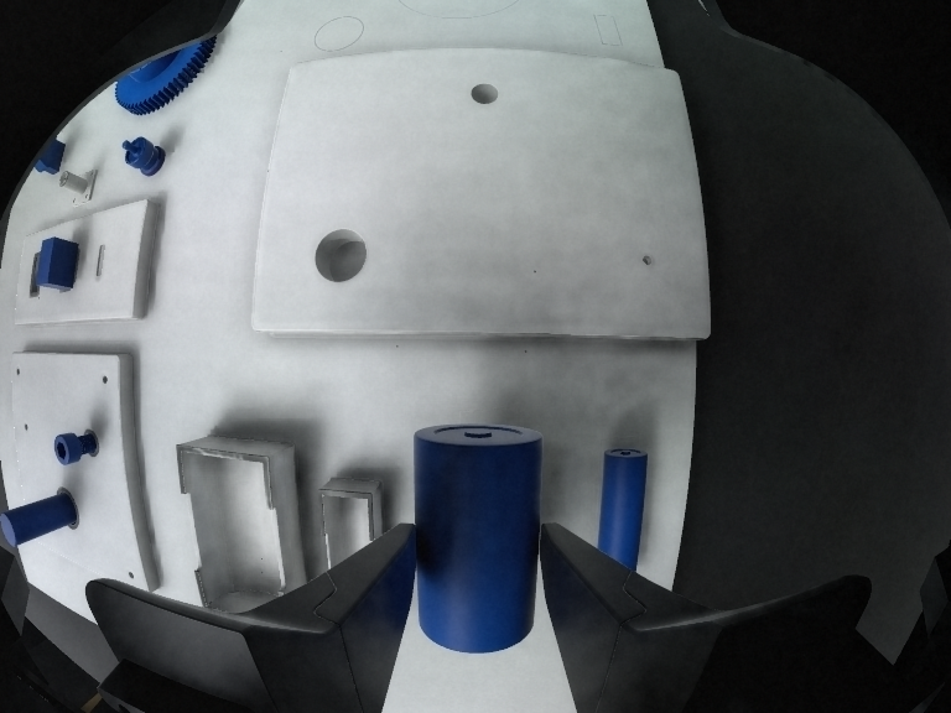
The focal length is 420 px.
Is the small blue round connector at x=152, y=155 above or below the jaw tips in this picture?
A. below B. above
B
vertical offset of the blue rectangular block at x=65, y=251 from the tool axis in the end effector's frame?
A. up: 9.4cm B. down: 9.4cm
A
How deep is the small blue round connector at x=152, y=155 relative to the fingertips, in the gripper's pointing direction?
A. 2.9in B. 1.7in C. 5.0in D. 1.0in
B
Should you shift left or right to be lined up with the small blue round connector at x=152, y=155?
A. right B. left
B
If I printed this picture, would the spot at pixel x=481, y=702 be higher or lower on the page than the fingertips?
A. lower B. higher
A
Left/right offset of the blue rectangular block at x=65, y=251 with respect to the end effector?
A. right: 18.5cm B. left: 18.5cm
B
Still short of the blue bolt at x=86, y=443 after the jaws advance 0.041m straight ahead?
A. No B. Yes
A
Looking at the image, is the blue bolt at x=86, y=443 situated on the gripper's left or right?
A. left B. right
A
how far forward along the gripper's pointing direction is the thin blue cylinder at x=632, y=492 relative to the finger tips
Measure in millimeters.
17mm.
